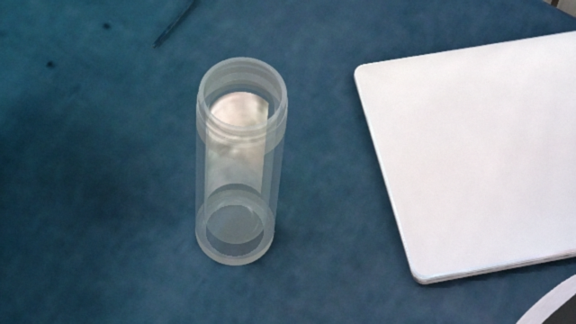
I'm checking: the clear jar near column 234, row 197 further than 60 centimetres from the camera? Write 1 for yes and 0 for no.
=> 1
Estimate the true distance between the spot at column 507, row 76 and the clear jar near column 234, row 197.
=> ~30.4 centimetres
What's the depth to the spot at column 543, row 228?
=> ~111.9 centimetres
